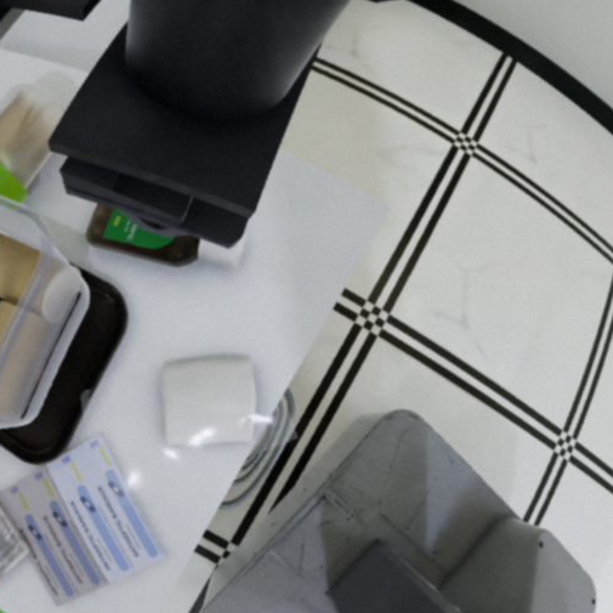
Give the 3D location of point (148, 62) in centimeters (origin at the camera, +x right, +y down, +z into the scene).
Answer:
(-4.2, -7.0, 10.7)

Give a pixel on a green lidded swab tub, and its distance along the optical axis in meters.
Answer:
(22, 147), 0.248 meters

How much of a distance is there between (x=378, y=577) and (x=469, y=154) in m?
1.057

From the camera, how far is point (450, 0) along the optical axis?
3.971ft

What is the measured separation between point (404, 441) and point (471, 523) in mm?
188

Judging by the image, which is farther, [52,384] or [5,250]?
[52,384]

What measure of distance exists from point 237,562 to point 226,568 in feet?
0.154

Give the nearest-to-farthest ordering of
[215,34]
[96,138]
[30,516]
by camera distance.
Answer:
1. [215,34]
2. [96,138]
3. [30,516]

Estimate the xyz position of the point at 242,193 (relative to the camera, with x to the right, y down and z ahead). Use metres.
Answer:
(-0.018, -0.033, 0.127)

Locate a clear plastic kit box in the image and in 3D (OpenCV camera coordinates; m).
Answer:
[26, 334], at (-0.142, 0.009, 0.195)

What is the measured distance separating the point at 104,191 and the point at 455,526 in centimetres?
70.2

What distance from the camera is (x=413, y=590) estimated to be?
16.32 inches

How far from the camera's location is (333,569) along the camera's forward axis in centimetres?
59.4

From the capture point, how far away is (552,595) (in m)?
0.471

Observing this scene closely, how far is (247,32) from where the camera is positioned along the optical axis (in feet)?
0.297

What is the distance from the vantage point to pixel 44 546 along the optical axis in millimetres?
226

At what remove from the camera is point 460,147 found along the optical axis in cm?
113.0

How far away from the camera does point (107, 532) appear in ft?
0.770

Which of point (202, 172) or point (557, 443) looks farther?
point (557, 443)
